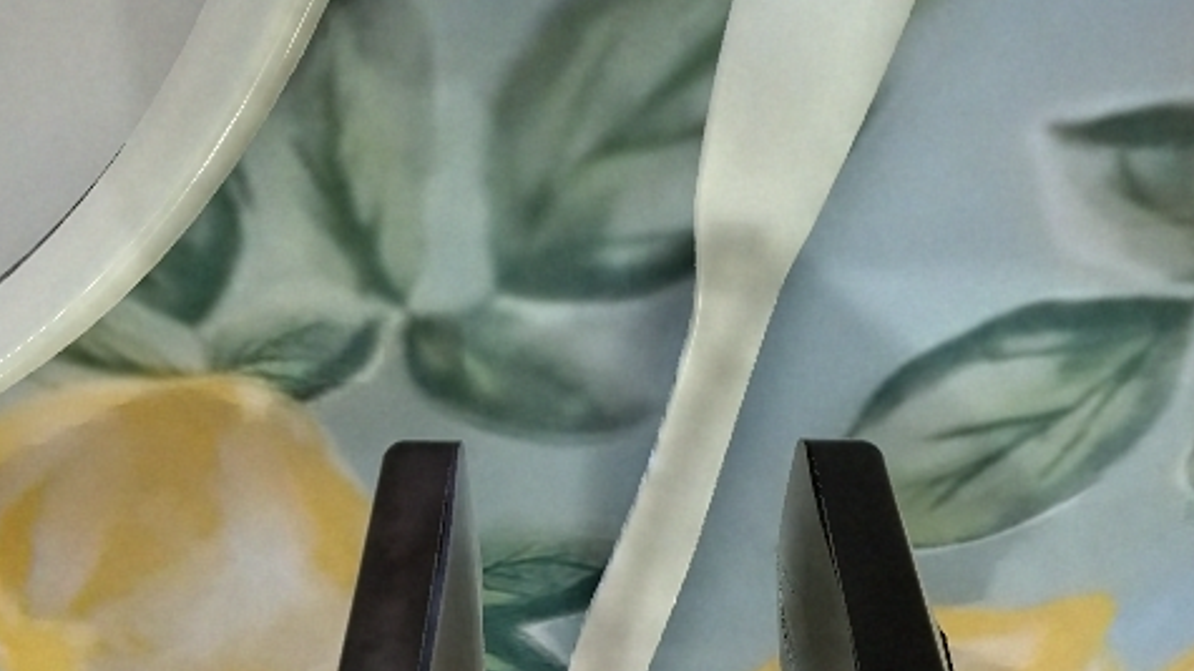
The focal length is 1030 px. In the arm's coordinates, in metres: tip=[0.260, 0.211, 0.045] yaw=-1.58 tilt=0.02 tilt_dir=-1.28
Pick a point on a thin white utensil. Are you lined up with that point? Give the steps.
Thin white utensil: at (770, 167)
Where the gripper would land: (624, 325)
Error right in the picture ~ 0.015 m
Error up in the picture ~ 0.022 m
Picture right, in the arm's axes = (cos(yaw), sin(yaw)) = (cos(-1.58), sin(-1.58)) = (-0.009, -1.000)
Picture up, in the arm's axes = (-sin(yaw), cos(yaw)) = (1.000, -0.009)
Move = error right * picture right + error up * picture up = 0.015 * (-0.009, -1.000) + 0.022 * (1.000, -0.009) = (0.022, -0.015) m
Goal = tip + move = (0.260, 0.211) + (0.022, -0.015) = (0.282, 0.196) m
Length of the move = sqrt(0.022**2 + (-0.015)**2) = 0.027 m
Lined up (within 0.02 m)? 0.027 >= 0.02, so no
